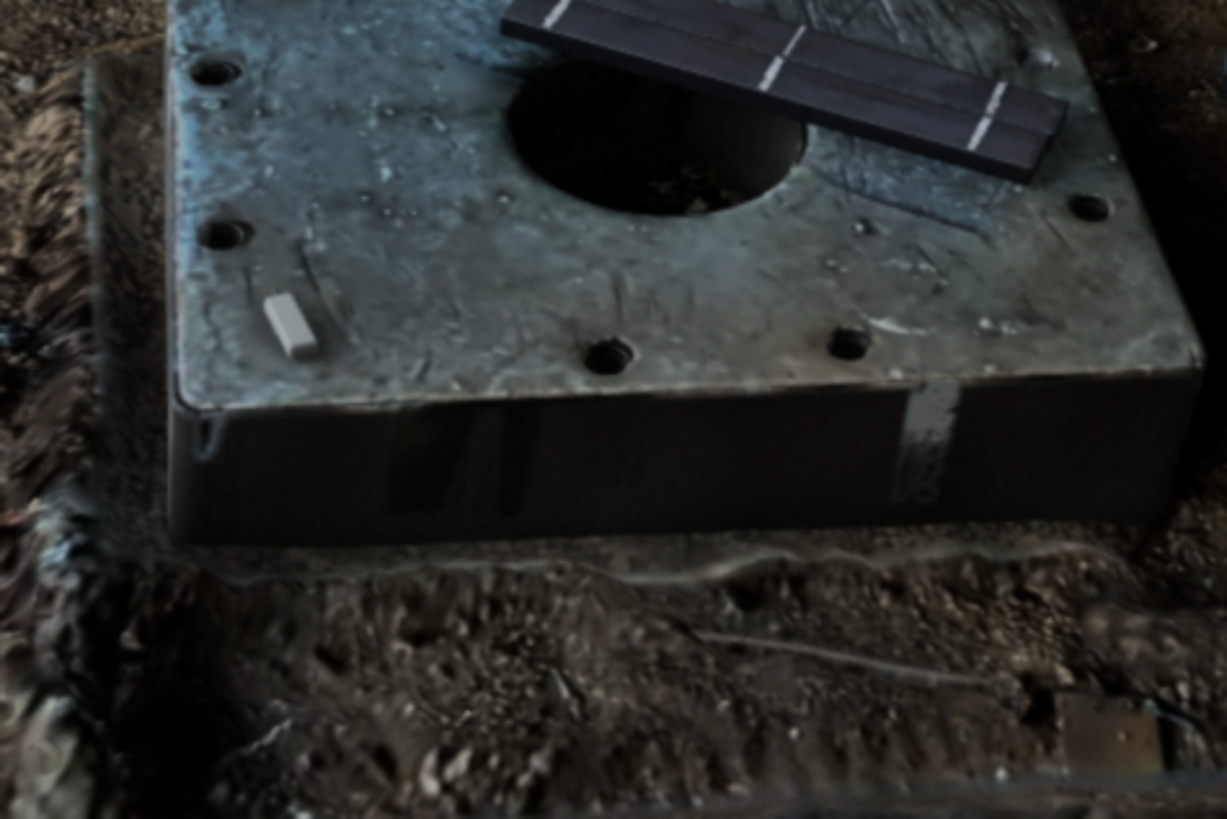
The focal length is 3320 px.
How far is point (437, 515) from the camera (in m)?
1.125
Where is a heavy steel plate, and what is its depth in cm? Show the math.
Location: (610, 373)
Edge pixels: (165, 237), (1156, 237)
Span in pixels = 1156 - 165 = 991 px
True span ≈ 35.4 cm
Depth = focal length · true span / span in pixels = 3320 · 35.4 / 991 = 118.6 cm
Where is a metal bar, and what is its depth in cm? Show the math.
Location: (897, 120)
Edge pixels: (506, 8), (1040, 161)
Span in pixels = √((1040 - 506)² + (161 - 8)²) = 555 px
True span ≈ 21.4 cm
Depth = focal length · true span / span in pixels = 3320 · 21.4 / 555 = 128.0 cm
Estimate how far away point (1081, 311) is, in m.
1.182
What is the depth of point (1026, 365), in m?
1.153
